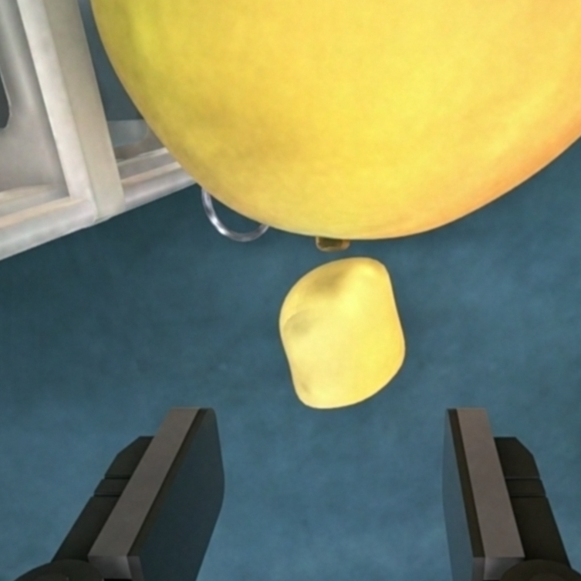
With respect to the gripper tips, the lateral displacement of the spot at pixel column 176, row 209 is 55 millimetres left.
With respect to the gripper tips, the lateral displacement of the spot at pixel column 434, row 211 is 18 millimetres right.
With respect to the gripper tips, the lateral displacement of the spot at pixel column 100, row 153 is 46 millimetres left.
The approach depth from the fingertips to the spot at pixel column 176, row 209 is about 102 millimetres.
Along the camera's viewing axis, the spot at pixel column 434, row 211 is 113 millimetres out.
The approach depth from the fingertips to the spot at pixel column 100, row 153 is about 37 millimetres.
